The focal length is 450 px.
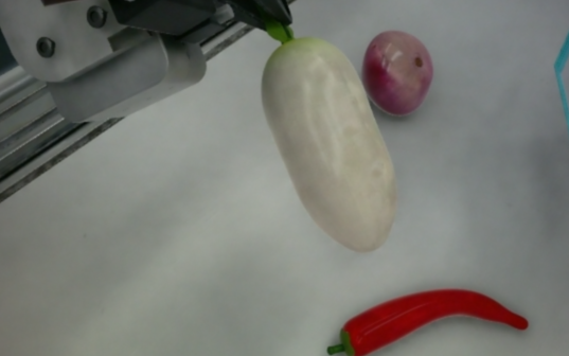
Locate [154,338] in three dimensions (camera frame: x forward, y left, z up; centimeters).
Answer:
(36.4, 10.4, -12.9)

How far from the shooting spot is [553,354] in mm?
377

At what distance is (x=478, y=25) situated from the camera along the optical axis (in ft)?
1.85

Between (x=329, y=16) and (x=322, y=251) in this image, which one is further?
(x=329, y=16)

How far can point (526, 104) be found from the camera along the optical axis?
0.51 metres

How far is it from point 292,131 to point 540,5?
20.75 inches

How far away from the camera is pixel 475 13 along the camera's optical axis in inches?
22.59

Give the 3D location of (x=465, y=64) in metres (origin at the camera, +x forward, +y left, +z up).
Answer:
(0.530, -0.215, 0.135)

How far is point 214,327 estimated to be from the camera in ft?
1.22

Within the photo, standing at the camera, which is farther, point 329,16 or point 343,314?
point 329,16

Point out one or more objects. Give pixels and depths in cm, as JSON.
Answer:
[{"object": "white radish", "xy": [308, 140], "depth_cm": 23.4}, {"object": "purple onion", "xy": [411, 75], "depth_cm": 44.1}, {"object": "red chili pepper", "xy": [386, 318], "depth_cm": 34.9}]

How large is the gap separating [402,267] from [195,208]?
0.20 metres

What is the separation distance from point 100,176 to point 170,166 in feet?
0.21

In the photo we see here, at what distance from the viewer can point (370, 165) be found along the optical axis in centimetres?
23.2

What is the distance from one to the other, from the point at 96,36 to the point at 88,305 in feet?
1.01

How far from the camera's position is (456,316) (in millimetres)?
387

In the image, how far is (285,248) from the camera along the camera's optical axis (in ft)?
1.33

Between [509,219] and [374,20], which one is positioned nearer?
[509,219]
